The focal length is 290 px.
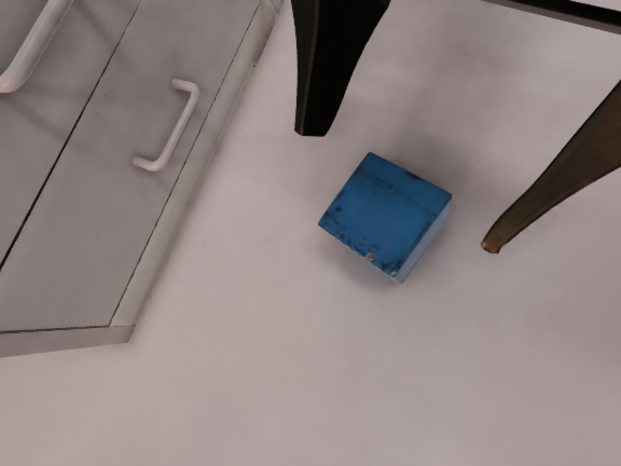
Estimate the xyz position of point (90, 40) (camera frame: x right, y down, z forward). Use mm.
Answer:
(-125, -110, 170)

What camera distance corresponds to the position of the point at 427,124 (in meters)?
0.197

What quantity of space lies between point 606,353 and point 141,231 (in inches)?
11.88

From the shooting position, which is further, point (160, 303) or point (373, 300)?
point (160, 303)

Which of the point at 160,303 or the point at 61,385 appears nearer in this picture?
the point at 160,303

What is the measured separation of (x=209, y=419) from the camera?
0.682 ft

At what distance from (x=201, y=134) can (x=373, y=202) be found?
0.177 meters

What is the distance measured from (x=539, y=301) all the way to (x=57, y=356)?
1.293 feet

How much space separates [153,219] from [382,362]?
203 millimetres

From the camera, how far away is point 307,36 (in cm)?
12.5

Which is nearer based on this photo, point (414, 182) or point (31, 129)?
point (414, 182)

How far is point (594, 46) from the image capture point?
0.552 ft

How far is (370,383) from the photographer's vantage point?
173 mm

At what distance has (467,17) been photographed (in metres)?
0.205

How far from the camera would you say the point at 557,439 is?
0.135 meters

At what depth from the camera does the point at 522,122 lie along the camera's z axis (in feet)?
0.571

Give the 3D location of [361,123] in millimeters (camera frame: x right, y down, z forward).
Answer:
(40, -84, 218)
